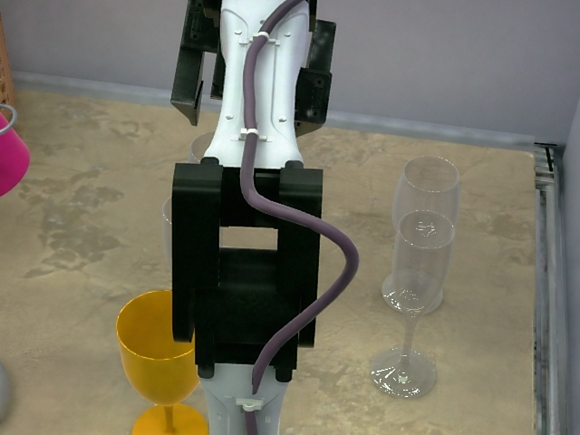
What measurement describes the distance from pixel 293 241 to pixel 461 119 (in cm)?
84.7

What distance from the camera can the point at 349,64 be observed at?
144.4 centimetres

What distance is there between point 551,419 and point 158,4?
713 mm

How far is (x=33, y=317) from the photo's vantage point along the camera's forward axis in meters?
1.211

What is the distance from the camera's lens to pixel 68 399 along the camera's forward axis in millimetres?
1132

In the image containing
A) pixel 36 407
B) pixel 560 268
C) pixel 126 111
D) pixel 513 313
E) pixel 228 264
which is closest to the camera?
pixel 228 264

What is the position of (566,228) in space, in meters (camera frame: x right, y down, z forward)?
(0.346, 0.014, 1.381)

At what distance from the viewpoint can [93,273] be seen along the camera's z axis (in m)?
1.262

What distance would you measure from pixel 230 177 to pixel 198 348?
11.3cm

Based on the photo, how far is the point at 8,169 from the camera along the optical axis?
1038mm

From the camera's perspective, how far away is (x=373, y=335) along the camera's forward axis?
1208mm

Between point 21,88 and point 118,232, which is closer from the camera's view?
point 118,232

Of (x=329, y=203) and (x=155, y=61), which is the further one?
(x=155, y=61)

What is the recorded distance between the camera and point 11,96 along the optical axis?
146.1 centimetres

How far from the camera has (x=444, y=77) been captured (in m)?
1.433

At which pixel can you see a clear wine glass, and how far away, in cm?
[431,262], 101.9 cm

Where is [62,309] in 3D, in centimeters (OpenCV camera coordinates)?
(-25.1, 10.2, 122.1)

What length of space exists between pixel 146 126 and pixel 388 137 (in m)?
0.320
